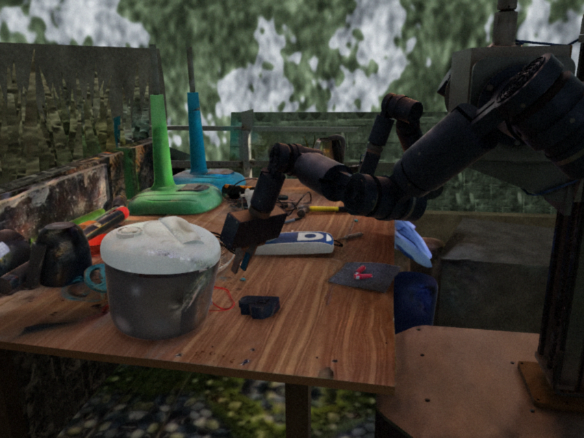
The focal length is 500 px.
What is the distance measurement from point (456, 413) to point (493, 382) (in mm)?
168

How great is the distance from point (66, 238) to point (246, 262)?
446 mm

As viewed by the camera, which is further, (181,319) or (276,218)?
(276,218)

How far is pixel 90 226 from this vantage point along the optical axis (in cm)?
155.2

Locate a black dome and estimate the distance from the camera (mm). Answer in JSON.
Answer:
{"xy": [49, 254], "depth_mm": 1207}

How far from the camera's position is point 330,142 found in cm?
214.5

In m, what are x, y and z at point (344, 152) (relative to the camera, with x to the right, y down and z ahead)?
(0.226, -0.288, 2.175)

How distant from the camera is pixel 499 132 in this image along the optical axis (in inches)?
34.66

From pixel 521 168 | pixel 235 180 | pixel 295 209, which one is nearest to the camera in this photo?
pixel 521 168

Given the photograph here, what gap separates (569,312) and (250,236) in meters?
0.710

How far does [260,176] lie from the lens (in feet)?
3.606

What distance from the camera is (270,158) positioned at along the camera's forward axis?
1.106m

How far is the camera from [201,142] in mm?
2194

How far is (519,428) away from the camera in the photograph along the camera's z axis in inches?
42.19

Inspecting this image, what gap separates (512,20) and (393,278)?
60.9cm

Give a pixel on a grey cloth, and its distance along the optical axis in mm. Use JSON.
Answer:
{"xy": [376, 284], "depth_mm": 1196}

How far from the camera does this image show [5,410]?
48.21 inches

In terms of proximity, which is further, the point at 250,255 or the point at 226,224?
the point at 250,255

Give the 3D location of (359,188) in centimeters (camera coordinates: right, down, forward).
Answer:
(11.7, -5.3, 86.1)
